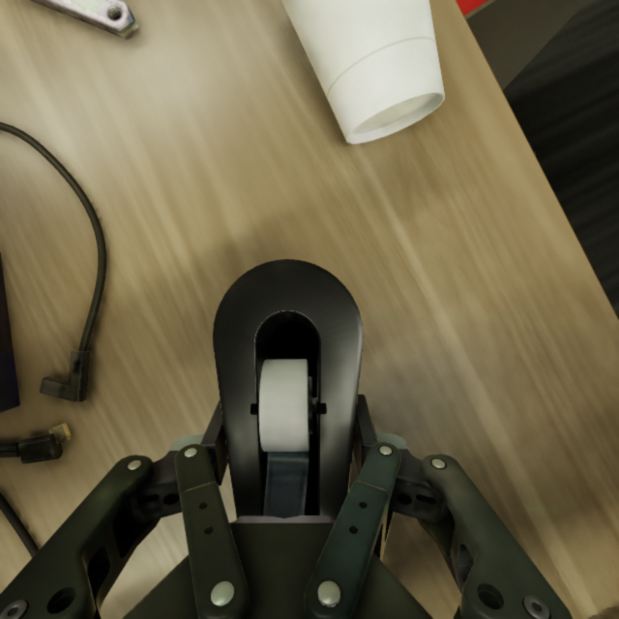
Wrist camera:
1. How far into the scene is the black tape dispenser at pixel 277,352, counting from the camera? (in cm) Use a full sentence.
The camera sees the black tape dispenser at pixel 277,352 at a depth of 19.4cm.
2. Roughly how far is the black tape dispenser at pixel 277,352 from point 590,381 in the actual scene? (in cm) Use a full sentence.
In the real scene, the black tape dispenser at pixel 277,352 and point 590,381 are separated by 22.3cm, point to point.
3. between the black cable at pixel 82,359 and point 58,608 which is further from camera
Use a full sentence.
When the black cable at pixel 82,359 and point 58,608 are compared by camera distance, the farther is the black cable at pixel 82,359.
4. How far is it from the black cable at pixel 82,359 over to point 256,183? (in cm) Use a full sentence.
Between the black cable at pixel 82,359 and point 256,183, the distance is 15.9cm.
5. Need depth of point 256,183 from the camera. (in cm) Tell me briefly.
Looking through the camera, point 256,183 is about 24.1cm away.
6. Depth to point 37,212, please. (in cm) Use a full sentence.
Seen from the camera, point 37,212 lies at a depth of 23.4cm.
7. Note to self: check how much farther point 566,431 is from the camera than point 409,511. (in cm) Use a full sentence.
Taking point 409,511 as the reference, point 566,431 is farther away by 11.6cm.
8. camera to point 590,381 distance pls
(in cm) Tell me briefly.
Measured from the camera, point 590,381 is 25.0cm away.
